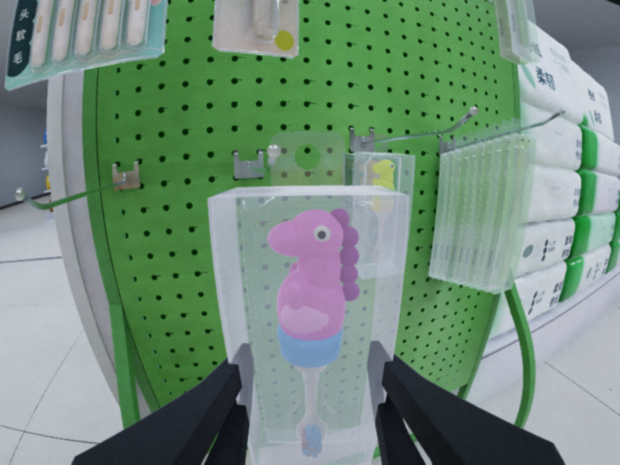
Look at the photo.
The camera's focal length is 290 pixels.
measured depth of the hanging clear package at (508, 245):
25 cm
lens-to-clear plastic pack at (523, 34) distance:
18 cm
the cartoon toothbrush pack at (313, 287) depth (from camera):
7 cm
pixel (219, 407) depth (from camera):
6 cm
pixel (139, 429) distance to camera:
4 cm
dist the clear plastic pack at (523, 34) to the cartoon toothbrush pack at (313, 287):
30 cm
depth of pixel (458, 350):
46 cm
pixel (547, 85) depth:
45 cm
